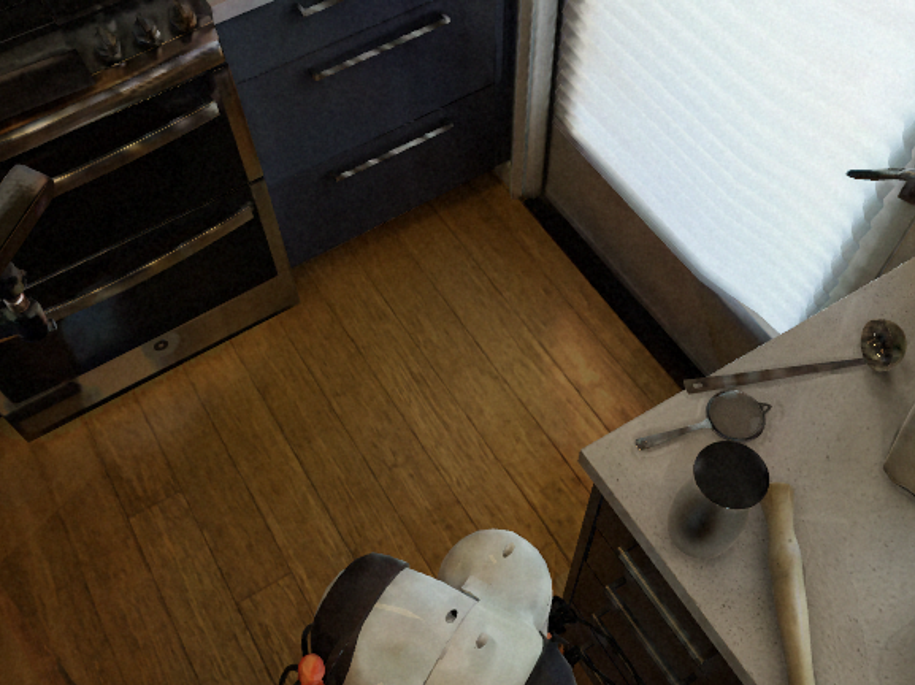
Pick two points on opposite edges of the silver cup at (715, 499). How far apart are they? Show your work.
Physical span ≈ 7.8 cm
Edges: (684, 482), (748, 518)
Apparent span = √((748 − 684)² + (518 − 482)²) = 73 px
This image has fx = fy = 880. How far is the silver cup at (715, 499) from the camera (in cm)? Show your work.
Depth = focal length × physical span / apparent span = 880 × 7.8 / 73 = 94.0 cm
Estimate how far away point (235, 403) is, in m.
2.218
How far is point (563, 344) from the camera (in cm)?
228.8
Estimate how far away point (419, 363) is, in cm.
226.7
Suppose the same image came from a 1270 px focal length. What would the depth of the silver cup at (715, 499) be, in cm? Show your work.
Depth = focal length × physical span / apparent span = 1270 × 7.8 / 73 = 135.7 cm
